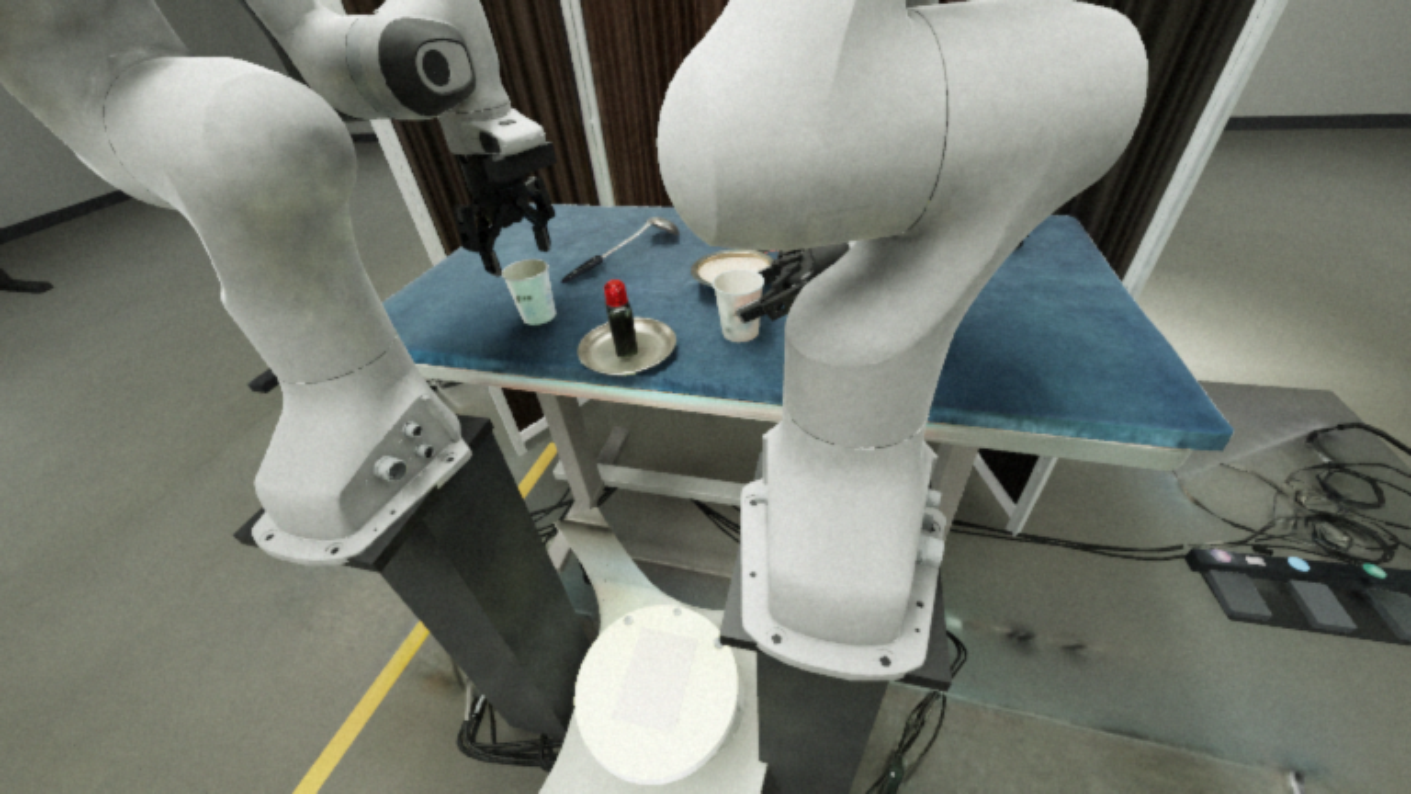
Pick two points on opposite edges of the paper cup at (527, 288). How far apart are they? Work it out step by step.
Real size ≈ 10.4 cm
Opposite edges: (523, 259), (533, 325)
Apparent size = √((533 - 523)² + (325 - 259)²) = 67 px
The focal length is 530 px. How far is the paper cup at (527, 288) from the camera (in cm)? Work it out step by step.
Depth = focal length · real size / apparent size = 530 · 10.4 / 67 = 82.3 cm
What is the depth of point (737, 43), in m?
0.23
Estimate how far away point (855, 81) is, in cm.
22.9
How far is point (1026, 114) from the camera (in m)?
0.24
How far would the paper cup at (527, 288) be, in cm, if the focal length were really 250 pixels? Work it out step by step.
Depth = focal length · real size / apparent size = 250 · 10.4 / 67 = 38.8 cm
